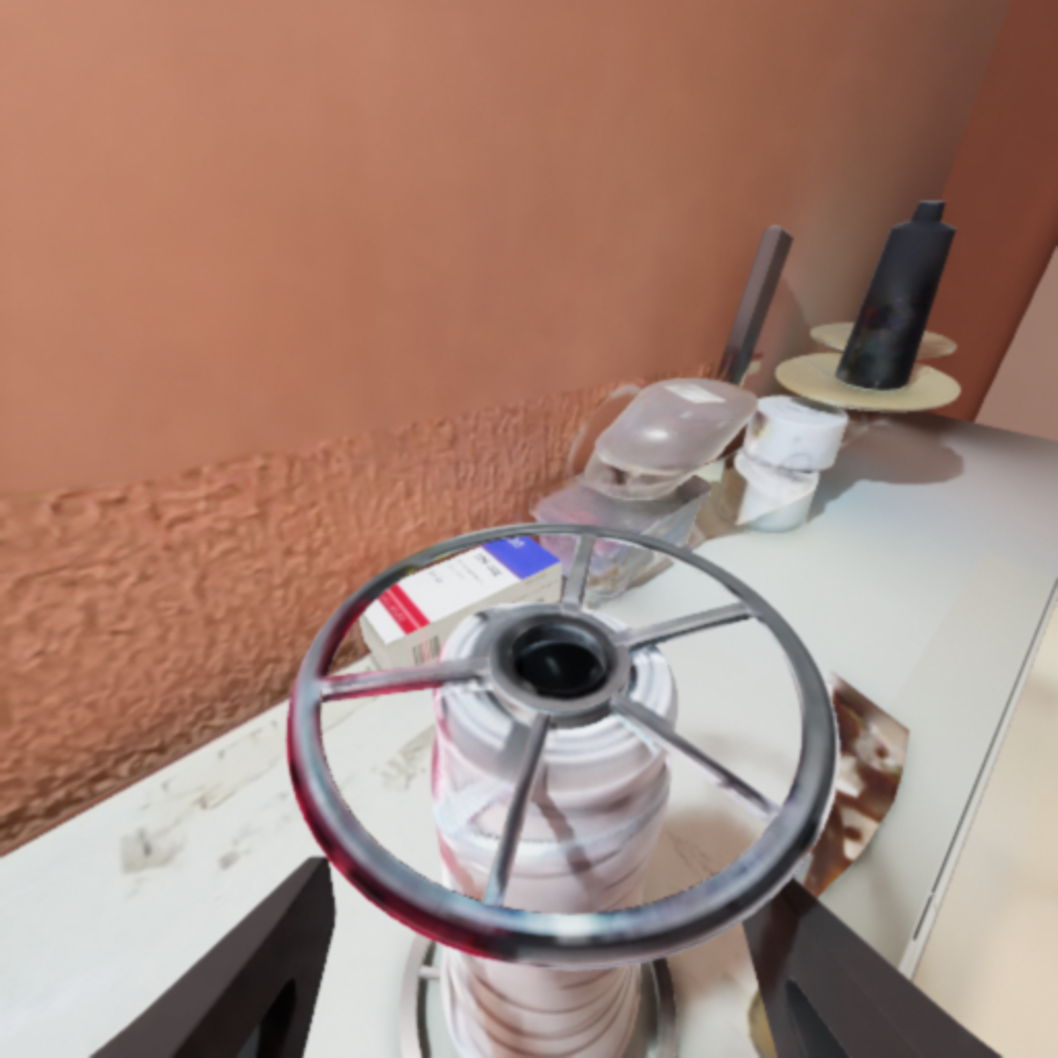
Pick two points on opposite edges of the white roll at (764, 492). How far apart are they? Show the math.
Actual span ≈ 4.7 cm
Opposite edges: (753, 530), (771, 469)
Span in the image = √((771 − 753)² + (530 − 469)²) = 64 px
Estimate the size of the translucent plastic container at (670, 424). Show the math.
Actual span ≈ 9.4 cm
Opposite edges: (612, 495), (720, 381)
Span in the image = √((720 − 612)² + (495 − 381)²) = 157 px
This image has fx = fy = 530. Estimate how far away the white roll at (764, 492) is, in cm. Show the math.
Depth = focal length × actual span ÷ span in the image = 530 × 4.7 ÷ 64 = 38.9 cm
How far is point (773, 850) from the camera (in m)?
0.065
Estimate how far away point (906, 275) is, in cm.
33.5
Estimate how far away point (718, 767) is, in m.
0.075
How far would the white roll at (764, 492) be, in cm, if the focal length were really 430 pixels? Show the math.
Depth = focal length × actual span ÷ span in the image = 430 × 4.7 ÷ 64 = 31.6 cm
